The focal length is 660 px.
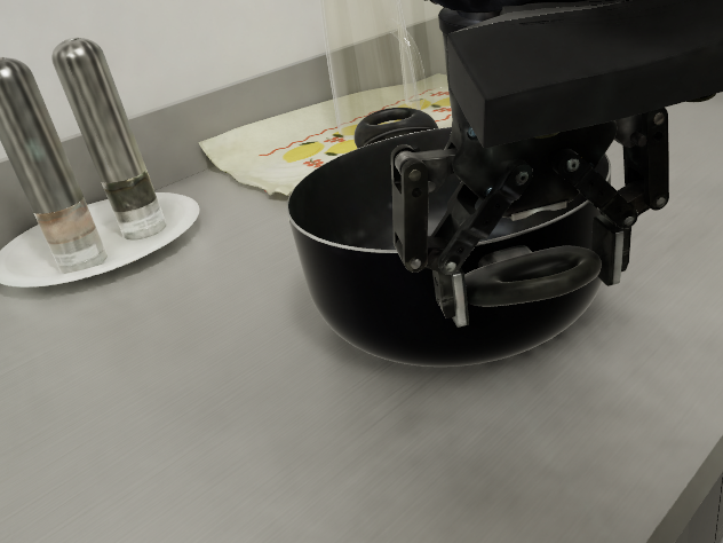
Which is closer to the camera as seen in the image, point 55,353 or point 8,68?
point 55,353

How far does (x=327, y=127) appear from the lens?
1042 millimetres

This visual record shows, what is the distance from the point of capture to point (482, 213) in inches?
12.47

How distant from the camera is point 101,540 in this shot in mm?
387

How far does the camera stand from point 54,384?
21.38 inches

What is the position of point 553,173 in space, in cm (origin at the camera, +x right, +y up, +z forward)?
(9.5, 4.8, 32.0)

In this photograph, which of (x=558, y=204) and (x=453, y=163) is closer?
(x=453, y=163)

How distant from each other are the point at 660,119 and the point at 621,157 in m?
0.458

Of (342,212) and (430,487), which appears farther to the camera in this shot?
(342,212)

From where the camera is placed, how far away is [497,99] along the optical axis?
19.7 centimetres

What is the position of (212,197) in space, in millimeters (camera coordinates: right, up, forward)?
(-191, 96, 866)

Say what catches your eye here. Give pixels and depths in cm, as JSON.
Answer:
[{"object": "pepper grinder", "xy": [141, 201], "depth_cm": 75.8}]

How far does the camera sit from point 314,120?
105.2 centimetres

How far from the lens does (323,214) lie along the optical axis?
578mm

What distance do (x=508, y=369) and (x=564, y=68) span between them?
11.16 inches

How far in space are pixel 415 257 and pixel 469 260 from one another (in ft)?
0.262

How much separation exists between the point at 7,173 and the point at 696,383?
2.516 ft

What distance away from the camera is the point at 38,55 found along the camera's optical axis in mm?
810
